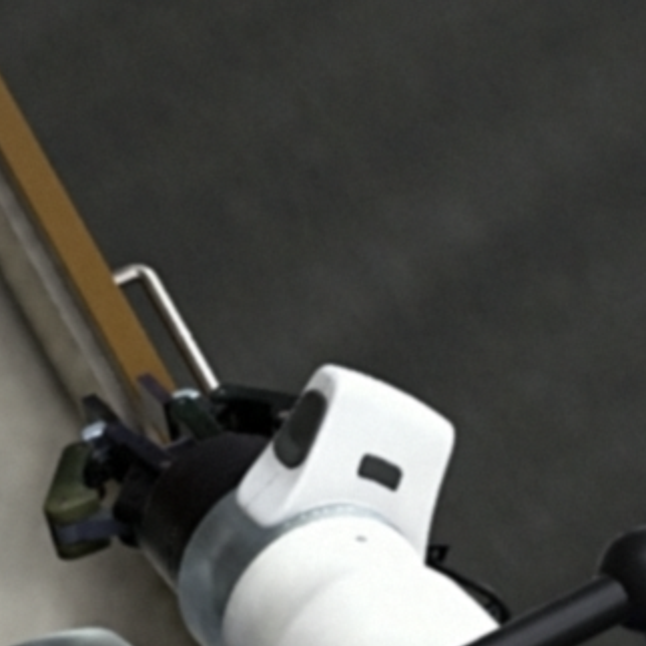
> Tell me the distance from the viewpoint to the point at (334, 630). (Unit: m)
0.663
> When you look at this picture and think about how far things are from the camera, which would you say is nearer, the point at (398, 570) or the point at (111, 390)?
point at (398, 570)
> How far off is the point at (350, 460) from whoever took this picture (m)?
0.739
> Does the point at (356, 410) lie beyond 0.51m of the camera?
Yes
> what is distance of the point at (53, 267) to the camera
(Unit: m)
1.006
> Not the pixel distance, the real one: how far is the point at (53, 267) from the point at (245, 476) (m)?
0.290
> Give me the depth of the point at (245, 476). (Unit: m)
0.752
